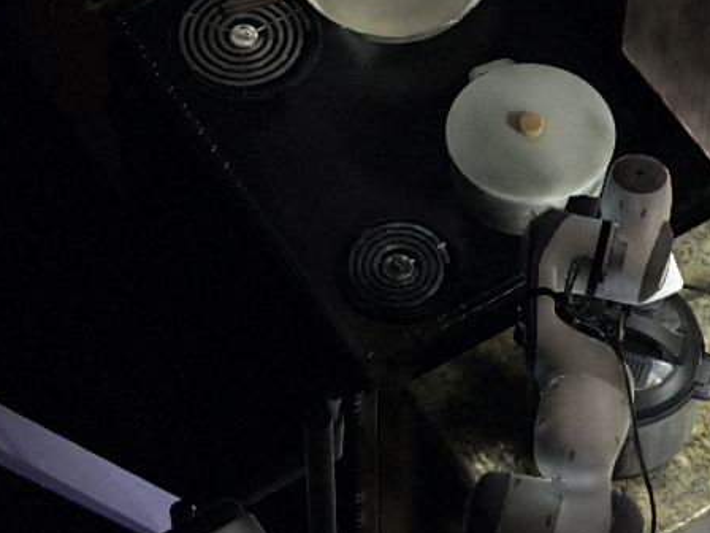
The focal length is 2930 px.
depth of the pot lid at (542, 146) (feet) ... 13.8
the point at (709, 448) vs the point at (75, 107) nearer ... point at (709, 448)
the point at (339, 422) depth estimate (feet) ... 12.9
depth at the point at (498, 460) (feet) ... 13.6
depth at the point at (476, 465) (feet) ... 13.6
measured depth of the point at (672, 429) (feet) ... 13.2
